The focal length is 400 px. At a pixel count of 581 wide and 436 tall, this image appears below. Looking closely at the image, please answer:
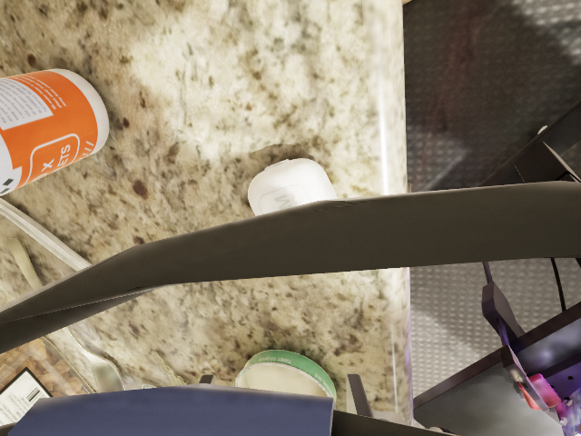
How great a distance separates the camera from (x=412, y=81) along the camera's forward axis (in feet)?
3.499

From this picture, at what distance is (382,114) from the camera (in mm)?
189

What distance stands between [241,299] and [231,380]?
0.278 ft

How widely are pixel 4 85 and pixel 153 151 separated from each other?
0.245 feet

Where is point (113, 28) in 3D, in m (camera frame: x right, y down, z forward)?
(-0.092, -0.098, 0.205)

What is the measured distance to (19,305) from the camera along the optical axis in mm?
32

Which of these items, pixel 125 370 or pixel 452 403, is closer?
pixel 125 370

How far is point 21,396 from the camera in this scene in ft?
1.038

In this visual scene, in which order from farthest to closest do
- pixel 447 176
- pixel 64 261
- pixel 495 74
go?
pixel 447 176 > pixel 495 74 > pixel 64 261

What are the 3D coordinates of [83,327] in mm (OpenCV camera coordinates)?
(-173, 92, 333)

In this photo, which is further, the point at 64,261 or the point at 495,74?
the point at 495,74

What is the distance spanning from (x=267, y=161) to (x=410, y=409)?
207 millimetres

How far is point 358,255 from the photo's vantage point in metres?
0.023

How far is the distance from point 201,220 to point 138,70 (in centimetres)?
9.1

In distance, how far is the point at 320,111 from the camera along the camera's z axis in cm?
19.5

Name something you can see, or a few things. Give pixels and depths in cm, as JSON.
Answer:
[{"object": "white plastic spoon", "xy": [67, 253], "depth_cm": 29.1}]

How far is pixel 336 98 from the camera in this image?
190 millimetres

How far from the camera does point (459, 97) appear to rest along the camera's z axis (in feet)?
3.455
